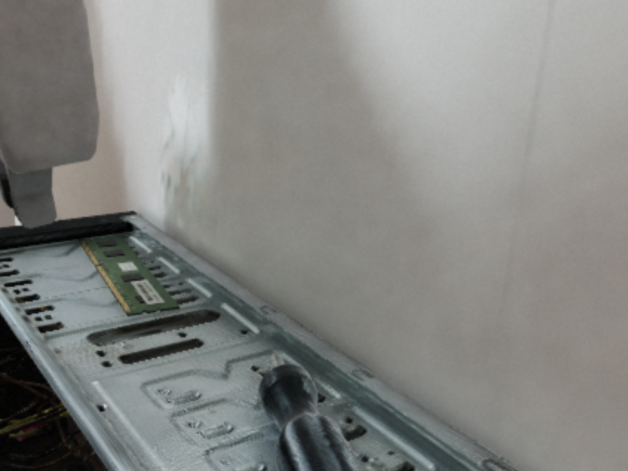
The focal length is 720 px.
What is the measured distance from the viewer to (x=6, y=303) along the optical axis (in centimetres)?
38.6

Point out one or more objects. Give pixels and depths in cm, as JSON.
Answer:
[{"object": "green ram module", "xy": [138, 281], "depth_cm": 43.7}, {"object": "black screwdriver", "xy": [288, 398], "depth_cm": 28.8}]

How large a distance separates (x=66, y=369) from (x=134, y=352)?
0.04 metres

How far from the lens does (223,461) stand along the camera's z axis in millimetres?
281

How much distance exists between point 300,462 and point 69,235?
0.32 metres

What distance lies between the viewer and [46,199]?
35.9 cm

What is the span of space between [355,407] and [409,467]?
0.04m

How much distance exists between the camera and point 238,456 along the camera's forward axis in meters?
0.28

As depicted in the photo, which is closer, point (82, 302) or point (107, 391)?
point (107, 391)

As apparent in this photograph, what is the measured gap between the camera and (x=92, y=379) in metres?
0.33

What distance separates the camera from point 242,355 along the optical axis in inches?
14.26

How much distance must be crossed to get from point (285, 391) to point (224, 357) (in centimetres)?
7.6

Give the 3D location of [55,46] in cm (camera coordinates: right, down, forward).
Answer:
(-9.8, -7.1, 27.3)

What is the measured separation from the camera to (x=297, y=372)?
0.30 metres

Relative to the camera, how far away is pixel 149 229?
51.0 centimetres

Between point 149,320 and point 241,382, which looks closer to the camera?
point 241,382

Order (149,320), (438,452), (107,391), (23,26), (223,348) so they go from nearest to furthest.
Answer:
(23,26) → (438,452) → (107,391) → (223,348) → (149,320)

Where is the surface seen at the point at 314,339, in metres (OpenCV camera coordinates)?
(0.000, 0.053, 0.363)
